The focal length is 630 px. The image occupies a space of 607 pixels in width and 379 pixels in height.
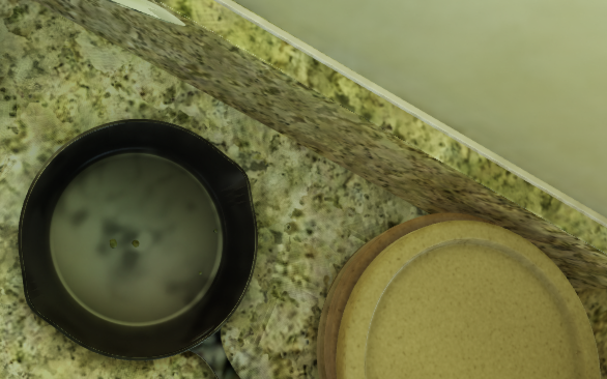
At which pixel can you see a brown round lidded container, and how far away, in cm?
(456, 334), 43.9 cm

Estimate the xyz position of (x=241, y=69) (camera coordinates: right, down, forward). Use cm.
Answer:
(-4.0, -7.8, 40.6)

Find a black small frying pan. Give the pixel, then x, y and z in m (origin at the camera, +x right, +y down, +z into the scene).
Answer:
[141,280], at (-0.112, 0.063, 0.431)

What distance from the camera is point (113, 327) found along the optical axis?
419mm

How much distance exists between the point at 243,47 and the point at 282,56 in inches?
0.98

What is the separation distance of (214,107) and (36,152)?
0.134 meters

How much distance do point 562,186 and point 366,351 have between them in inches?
6.84

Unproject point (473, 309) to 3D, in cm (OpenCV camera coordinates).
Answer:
(11.2, 8.0, 44.7)

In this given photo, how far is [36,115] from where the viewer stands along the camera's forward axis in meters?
0.421

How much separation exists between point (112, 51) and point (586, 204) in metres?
0.350

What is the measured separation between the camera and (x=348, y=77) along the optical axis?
402 mm

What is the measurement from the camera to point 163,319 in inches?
17.06

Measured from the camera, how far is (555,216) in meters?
0.451

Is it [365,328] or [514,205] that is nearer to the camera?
[365,328]

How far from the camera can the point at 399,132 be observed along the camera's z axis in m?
0.414

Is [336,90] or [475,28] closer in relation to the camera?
[475,28]

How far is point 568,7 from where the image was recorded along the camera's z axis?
0.287 m

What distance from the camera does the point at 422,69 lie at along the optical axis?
37.8 cm

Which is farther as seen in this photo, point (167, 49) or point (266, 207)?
point (266, 207)
